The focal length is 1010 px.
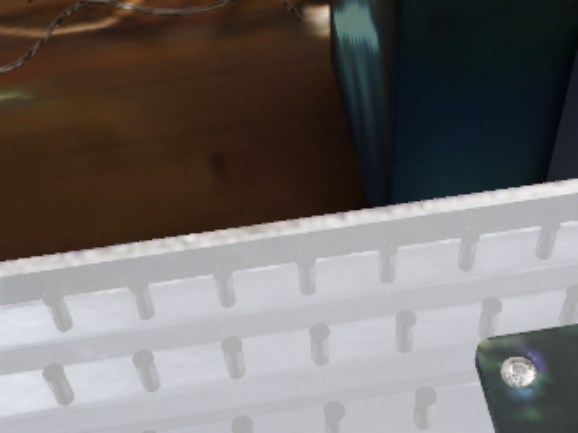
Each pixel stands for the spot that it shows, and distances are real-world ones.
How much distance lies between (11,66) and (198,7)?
11.10 inches

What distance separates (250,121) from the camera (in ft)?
4.528

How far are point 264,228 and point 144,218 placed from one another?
92.5cm

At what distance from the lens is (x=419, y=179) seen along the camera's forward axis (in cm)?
110.3

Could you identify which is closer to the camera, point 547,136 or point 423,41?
point 423,41

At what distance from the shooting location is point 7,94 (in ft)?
4.703

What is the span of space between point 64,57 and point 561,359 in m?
1.295

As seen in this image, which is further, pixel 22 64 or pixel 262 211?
pixel 22 64

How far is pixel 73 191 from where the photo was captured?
131.9 cm

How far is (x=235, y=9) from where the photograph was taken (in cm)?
151.9

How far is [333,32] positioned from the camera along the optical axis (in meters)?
1.361

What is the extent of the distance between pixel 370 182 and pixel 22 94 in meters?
0.530

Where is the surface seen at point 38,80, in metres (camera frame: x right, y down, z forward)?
(-0.356, -0.193, 1.448)

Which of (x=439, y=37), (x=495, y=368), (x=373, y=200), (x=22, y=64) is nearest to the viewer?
(x=495, y=368)

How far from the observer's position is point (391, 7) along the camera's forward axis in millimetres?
925

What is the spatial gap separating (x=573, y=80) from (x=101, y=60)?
2.382ft

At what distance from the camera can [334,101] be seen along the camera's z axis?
139.5cm

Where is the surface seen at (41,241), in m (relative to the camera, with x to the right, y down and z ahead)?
(-0.309, 0.031, 1.273)

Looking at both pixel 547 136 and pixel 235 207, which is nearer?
pixel 547 136

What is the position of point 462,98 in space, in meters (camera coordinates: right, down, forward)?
(0.173, -0.118, 1.011)

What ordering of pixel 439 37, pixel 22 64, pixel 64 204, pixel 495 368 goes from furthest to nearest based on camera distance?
pixel 22 64 > pixel 64 204 > pixel 439 37 > pixel 495 368

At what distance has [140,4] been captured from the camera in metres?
1.537

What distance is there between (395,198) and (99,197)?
0.408 m
